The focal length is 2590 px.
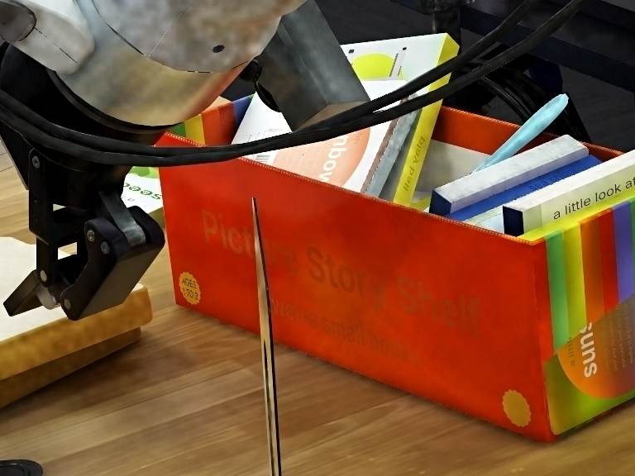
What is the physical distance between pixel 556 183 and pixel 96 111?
21.3cm

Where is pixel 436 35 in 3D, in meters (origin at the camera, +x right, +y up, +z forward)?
(0.059, 0.100, 1.283)

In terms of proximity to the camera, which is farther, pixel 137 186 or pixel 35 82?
pixel 137 186

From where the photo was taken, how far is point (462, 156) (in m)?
1.270

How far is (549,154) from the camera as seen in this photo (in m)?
1.181

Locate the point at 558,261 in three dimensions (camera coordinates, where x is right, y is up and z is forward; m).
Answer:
(0.103, -0.010, 1.104)

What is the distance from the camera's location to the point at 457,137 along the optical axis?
49.95 inches

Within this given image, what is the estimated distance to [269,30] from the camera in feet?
3.350

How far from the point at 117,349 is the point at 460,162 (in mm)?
191

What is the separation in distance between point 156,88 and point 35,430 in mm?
235

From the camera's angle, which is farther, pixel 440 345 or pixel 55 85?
pixel 440 345

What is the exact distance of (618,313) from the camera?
1.137m

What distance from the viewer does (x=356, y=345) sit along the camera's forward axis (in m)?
1.208

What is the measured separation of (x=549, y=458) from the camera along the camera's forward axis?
1114mm

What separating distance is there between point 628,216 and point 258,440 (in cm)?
19.3

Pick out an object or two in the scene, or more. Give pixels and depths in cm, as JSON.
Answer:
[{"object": "book", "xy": [487, 182], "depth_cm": 115.7}, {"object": "light blue spoon", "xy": [522, 134], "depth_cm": 122.0}]

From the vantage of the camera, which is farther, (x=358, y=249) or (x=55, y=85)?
(x=358, y=249)

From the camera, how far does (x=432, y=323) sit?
1.158 metres
